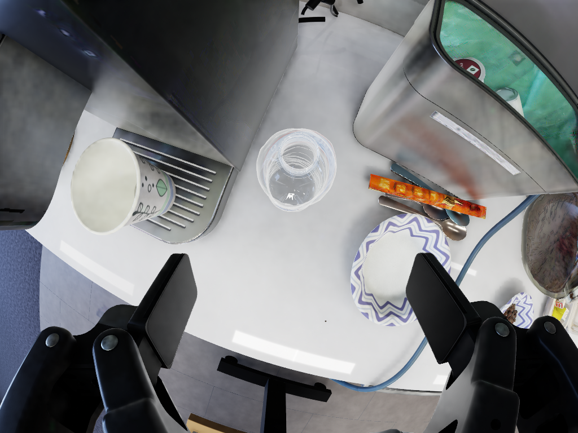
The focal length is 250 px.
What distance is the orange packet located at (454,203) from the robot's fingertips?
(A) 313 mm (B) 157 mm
A
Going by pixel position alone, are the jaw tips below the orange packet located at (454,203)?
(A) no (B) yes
B
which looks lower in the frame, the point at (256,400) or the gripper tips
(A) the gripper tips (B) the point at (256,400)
B
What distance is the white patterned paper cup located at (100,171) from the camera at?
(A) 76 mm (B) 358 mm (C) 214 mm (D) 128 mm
C
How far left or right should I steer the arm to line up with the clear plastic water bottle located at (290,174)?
Left 4 mm
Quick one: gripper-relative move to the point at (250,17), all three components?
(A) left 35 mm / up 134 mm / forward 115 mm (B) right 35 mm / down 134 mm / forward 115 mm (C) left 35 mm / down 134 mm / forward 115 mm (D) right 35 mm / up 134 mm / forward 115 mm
A
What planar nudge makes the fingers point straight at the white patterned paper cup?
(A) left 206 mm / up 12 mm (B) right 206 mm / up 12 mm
A
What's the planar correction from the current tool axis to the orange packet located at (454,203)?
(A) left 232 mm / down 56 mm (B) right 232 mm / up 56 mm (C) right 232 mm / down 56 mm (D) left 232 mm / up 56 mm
C
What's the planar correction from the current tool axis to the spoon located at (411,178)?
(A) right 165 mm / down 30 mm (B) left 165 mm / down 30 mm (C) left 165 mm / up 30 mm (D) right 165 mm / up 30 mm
A
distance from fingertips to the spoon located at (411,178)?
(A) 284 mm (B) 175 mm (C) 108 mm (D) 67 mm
A
